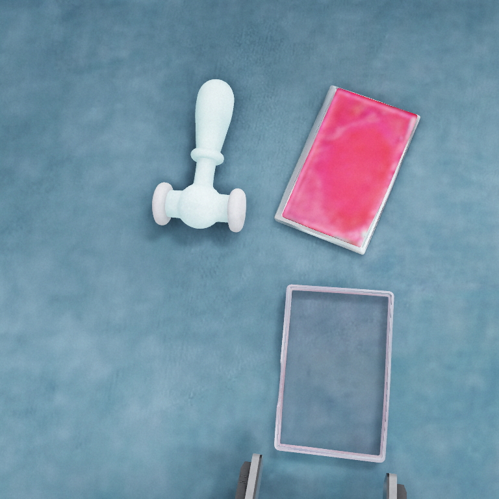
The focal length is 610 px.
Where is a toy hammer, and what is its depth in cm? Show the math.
Position in the image: (197, 203)
Opposite edges: (197, 228), (210, 80)
Size in pixels = sqrt((210 - 197)^2 + (228 - 80)^2) = 149 px
Real size: about 12.2 cm
Depth = focal length * real size / size in pixels = 610 * 12.2 / 149 = 49.9 cm
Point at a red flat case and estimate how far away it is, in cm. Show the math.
Position in the image: (342, 138)
Opposite edges: (318, 237), (374, 100)
Size in pixels = sqrt((374 - 318)^2 + (237 - 100)^2) = 148 px
Real size: about 12.2 cm
Depth = focal length * real size / size in pixels = 610 * 12.2 / 148 = 50.3 cm
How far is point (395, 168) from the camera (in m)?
0.486
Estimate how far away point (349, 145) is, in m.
0.494
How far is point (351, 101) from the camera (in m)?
0.499
